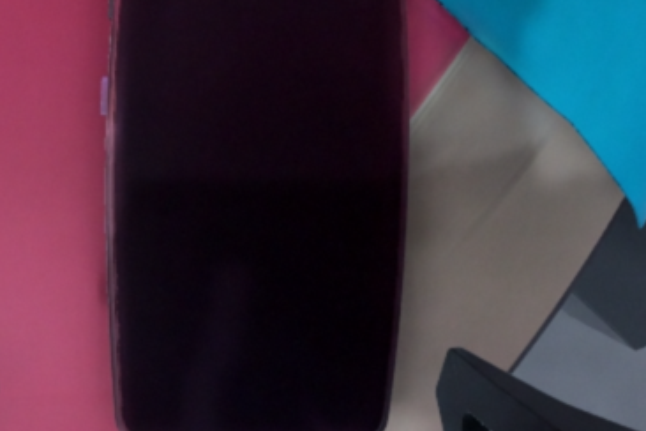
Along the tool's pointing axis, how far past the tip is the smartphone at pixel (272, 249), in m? roughly 0.040 m
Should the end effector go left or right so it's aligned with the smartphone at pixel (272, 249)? right
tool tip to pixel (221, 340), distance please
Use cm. roughly 3.5 cm
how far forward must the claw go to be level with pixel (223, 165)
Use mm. roughly 47 mm
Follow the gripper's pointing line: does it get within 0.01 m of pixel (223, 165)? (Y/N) N
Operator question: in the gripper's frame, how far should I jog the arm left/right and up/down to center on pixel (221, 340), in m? 0.001 m to the right, then 0.016 m down
